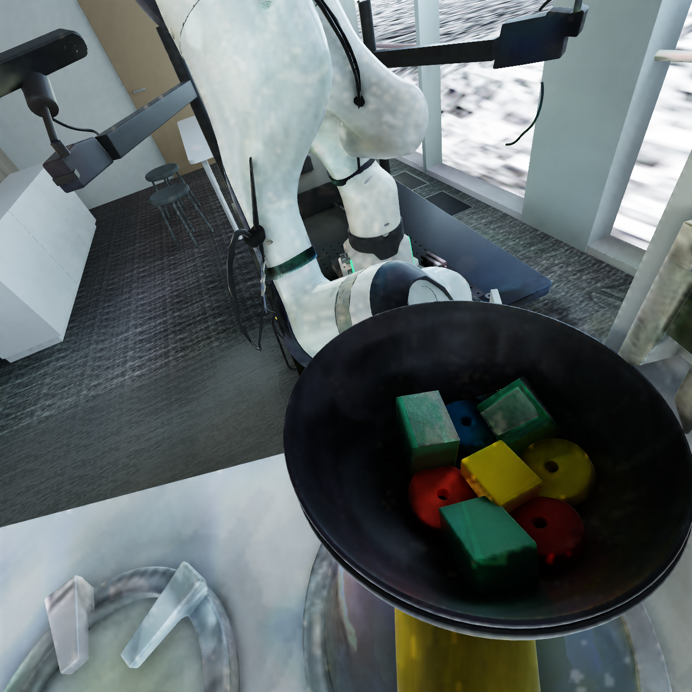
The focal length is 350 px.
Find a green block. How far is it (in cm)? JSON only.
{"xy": [415, 432], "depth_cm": 19.2}
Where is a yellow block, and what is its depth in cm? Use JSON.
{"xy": [486, 473], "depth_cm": 18.1}
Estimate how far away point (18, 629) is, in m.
0.217
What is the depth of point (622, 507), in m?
0.153
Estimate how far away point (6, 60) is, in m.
0.446
